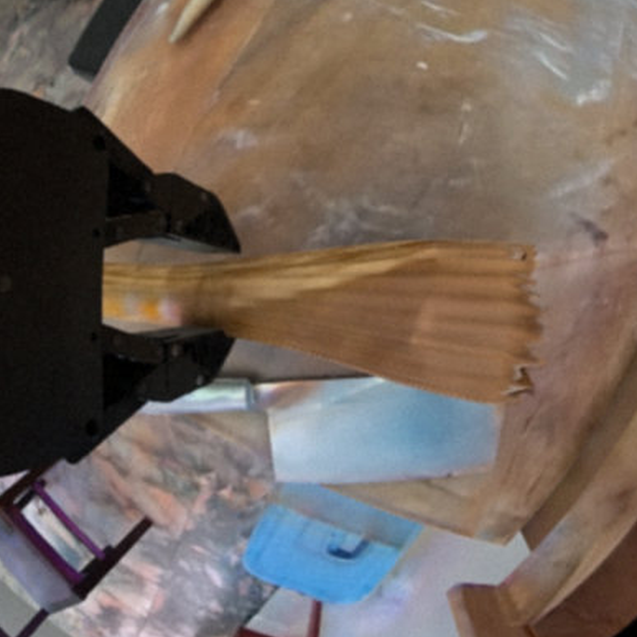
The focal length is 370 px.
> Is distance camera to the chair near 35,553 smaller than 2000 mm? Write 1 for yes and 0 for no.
1
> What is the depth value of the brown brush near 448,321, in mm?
Estimated at 125 mm.
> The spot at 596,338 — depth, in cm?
Close to 22.5 cm.
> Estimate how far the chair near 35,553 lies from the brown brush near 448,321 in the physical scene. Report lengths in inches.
Best guess: 46.5 in.
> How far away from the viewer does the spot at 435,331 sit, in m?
Around 0.129 m.
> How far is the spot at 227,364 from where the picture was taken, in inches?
Around 10.3 in.
